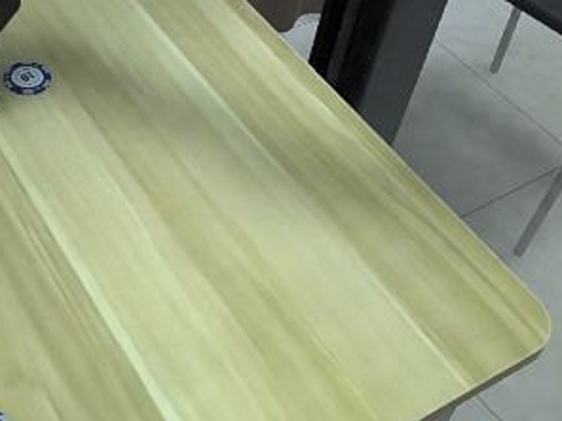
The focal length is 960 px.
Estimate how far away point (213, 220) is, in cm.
72.6
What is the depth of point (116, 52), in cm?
85.8
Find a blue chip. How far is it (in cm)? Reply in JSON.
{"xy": [27, 78], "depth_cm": 81.2}
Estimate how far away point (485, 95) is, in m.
2.064
